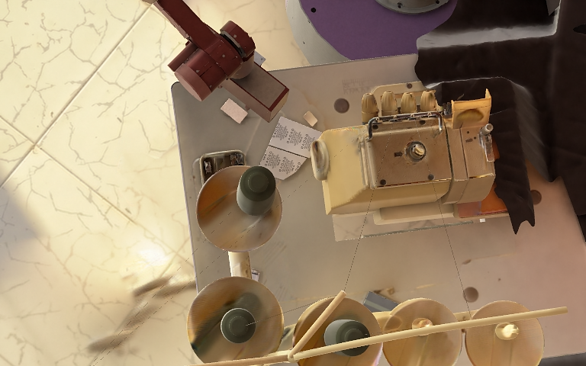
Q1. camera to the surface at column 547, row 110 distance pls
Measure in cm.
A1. about 168 cm

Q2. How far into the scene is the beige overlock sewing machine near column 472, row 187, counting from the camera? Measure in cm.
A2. about 149 cm

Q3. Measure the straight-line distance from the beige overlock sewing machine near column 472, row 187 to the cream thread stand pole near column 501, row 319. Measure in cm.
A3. about 44 cm

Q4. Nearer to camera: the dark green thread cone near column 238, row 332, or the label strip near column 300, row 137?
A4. the dark green thread cone

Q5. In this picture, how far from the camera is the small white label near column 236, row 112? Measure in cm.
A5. about 166 cm

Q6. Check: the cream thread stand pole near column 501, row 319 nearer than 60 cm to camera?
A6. no

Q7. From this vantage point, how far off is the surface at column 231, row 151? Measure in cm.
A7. about 164 cm

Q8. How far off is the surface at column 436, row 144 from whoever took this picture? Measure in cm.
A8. about 146 cm

